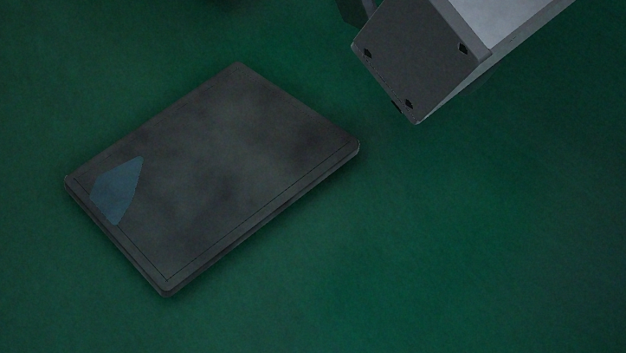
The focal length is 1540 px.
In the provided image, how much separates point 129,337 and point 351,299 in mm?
108

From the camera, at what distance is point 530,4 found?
1.884 feet

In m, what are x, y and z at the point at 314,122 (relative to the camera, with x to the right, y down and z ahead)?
(0.001, -0.027, 0.773)

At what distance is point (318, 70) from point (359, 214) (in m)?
0.083

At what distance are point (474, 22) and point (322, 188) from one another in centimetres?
21.8

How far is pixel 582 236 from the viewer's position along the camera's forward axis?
769mm

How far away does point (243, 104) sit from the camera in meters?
0.774

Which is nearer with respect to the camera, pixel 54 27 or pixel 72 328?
pixel 72 328

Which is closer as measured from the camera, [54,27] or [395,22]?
[395,22]

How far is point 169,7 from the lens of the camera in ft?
2.645

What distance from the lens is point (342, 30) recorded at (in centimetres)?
80.8

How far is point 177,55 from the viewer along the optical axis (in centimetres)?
79.4

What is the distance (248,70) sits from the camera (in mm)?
782

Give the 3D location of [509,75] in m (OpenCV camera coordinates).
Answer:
(0.102, -0.053, 0.805)

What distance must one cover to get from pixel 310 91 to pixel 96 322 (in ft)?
0.535

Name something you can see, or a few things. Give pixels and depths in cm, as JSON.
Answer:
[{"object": "dark grey rectangular slab", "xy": [196, 185], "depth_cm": 75.3}]

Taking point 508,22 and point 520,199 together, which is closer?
point 508,22

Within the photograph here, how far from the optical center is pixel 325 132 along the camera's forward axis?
771 mm
